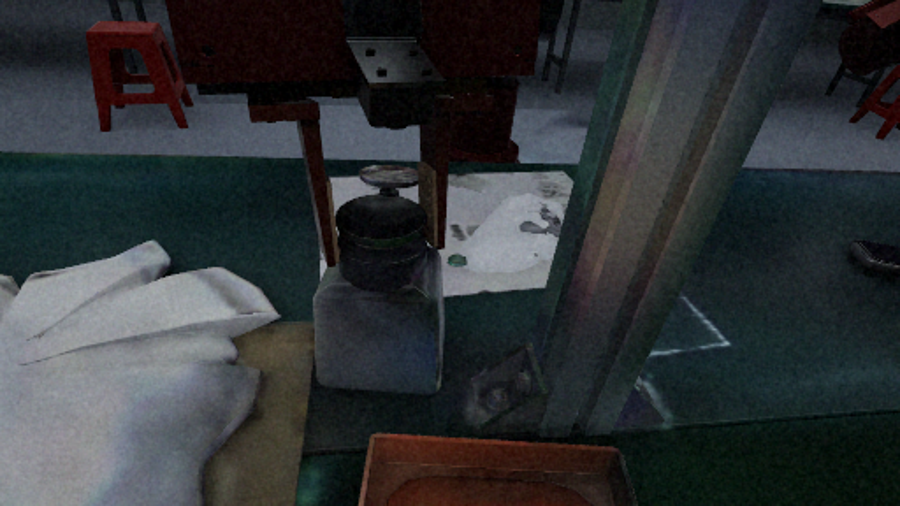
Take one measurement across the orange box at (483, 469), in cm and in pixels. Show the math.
Physical size ≈ 12.4 cm
Endpoints: (364, 469), (627, 469)
Size in pixels = 627 - 364 = 263 px
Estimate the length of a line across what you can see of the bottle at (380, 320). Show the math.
Physical size ≈ 6.9 cm
Endpoints: (315, 320), (444, 320)
Size in pixels = 444 - 315 = 129 px
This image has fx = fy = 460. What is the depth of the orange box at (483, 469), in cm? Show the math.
Distance = focal length · physical size / size in pixels = 460 · 12.4 / 263 = 21.7 cm
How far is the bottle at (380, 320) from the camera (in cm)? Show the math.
Distance = focal length · physical size / size in pixels = 460 · 6.9 / 129 = 24.6 cm
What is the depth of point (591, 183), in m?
0.19
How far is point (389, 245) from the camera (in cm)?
20.9
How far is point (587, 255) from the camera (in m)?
0.19
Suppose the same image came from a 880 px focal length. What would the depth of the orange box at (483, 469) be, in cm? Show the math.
Distance = focal length · physical size / size in pixels = 880 · 12.4 / 263 = 41.5 cm
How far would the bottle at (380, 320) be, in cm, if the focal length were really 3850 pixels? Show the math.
Distance = focal length · physical size / size in pixels = 3850 · 6.9 / 129 = 205.9 cm
